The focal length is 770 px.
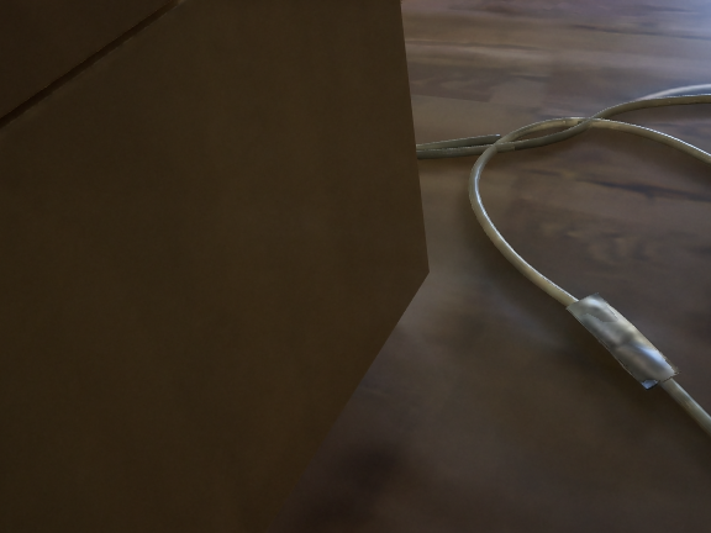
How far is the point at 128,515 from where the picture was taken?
228 millimetres

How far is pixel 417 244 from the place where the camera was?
0.386 metres

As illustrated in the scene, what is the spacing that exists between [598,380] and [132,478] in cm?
32.3

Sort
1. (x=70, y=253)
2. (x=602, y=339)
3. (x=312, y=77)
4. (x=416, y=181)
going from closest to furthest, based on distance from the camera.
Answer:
(x=70, y=253), (x=312, y=77), (x=416, y=181), (x=602, y=339)

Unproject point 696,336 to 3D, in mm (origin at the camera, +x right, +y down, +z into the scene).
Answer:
(211, 43, 485)

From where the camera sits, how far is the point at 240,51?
0.229 meters

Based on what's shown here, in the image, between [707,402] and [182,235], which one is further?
[707,402]

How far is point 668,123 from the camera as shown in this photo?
26.10 inches

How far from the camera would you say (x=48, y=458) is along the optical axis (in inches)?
7.65

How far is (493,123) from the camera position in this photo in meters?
0.706

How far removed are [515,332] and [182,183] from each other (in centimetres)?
33.6

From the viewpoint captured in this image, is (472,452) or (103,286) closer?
(103,286)

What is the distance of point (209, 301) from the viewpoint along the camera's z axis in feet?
0.791

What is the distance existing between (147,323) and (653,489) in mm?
307

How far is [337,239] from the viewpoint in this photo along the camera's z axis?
0.309 m

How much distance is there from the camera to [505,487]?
0.424 m

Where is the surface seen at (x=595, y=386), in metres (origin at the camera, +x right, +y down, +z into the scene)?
(0.144, 0.072, 0.467)

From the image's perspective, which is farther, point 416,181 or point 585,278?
point 585,278

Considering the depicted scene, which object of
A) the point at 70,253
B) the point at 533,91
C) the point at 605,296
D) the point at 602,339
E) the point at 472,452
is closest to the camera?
the point at 70,253

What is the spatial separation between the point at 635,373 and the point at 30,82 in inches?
15.25

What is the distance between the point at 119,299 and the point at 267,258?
0.070m

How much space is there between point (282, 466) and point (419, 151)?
41.9 centimetres

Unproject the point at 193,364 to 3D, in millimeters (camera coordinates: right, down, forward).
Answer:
(-51, 31, 240)
